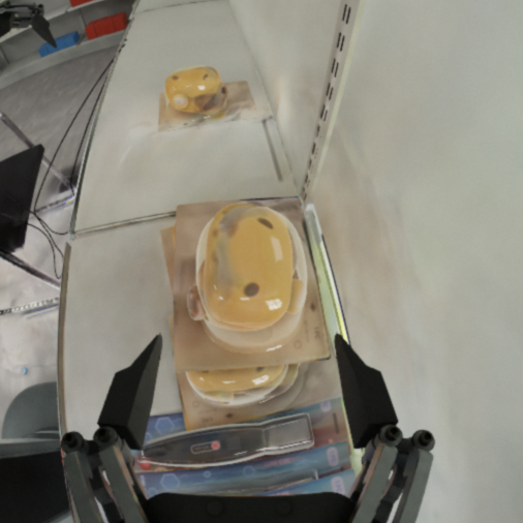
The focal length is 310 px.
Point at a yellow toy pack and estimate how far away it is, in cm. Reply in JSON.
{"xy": [244, 263], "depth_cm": 18.8}
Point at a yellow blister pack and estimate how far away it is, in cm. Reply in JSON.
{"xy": [196, 108], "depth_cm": 41.3}
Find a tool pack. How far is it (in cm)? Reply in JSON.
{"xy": [235, 445], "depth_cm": 24.5}
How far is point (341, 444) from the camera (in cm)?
26.6
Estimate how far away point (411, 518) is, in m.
0.062
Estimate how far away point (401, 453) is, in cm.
9.2
